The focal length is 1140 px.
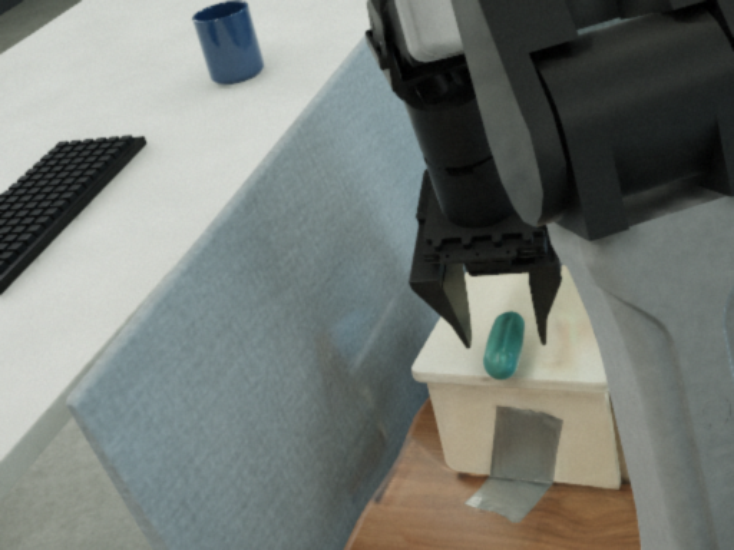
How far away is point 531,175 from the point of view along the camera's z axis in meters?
0.399

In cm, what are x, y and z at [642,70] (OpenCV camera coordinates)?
(9.5, -7.0, 39.1)

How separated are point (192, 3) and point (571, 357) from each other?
139.2cm

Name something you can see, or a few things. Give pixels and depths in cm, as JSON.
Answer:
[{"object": "computer keyboard", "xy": [37, 192], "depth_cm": 134.8}, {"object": "desk mug", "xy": [228, 33], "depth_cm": 154.3}, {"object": "green capsule-shaped toy", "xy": [503, 355], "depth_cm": 77.5}]

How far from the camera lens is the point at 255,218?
34.49 inches

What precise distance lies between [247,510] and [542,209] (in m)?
0.455

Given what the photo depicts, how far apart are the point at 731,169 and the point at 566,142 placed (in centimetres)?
6.2

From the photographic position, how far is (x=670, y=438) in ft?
1.393

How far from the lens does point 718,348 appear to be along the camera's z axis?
1.368ft

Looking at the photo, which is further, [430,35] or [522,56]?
[430,35]

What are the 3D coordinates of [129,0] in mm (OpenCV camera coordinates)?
(-442, -511, 2118)

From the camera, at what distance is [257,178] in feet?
2.922

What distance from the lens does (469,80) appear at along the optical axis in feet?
2.204

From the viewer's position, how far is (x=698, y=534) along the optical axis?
0.435 metres

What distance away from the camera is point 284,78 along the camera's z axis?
1560 millimetres

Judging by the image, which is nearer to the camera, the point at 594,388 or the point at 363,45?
the point at 594,388

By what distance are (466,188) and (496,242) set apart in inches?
1.66

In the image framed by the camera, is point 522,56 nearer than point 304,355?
Yes
